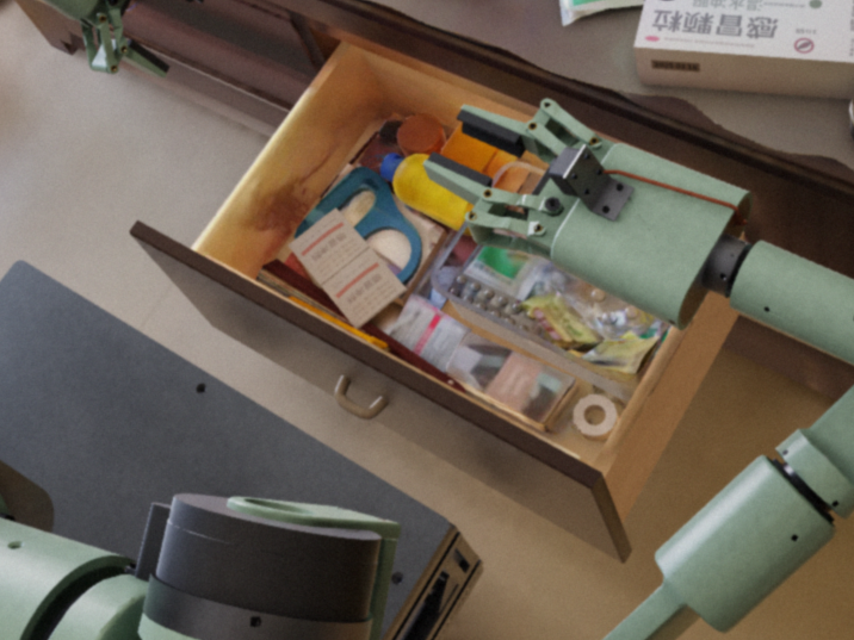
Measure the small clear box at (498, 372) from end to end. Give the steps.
True span ≈ 11.9 cm
Edge pixels: (455, 349), (566, 408)
Span in the image = sqrt((566 - 455)^2 + (408 - 349)^2) = 126 px
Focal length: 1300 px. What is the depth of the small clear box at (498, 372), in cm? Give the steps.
Distance = focal length * true span / span in the image = 1300 * 11.9 / 126 = 122.8 cm
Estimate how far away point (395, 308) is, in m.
1.331
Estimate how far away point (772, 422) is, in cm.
137.3
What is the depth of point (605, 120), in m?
1.112
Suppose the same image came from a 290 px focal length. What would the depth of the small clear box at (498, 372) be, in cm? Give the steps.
Distance = focal length * true span / span in the image = 290 * 11.9 / 126 = 27.4 cm
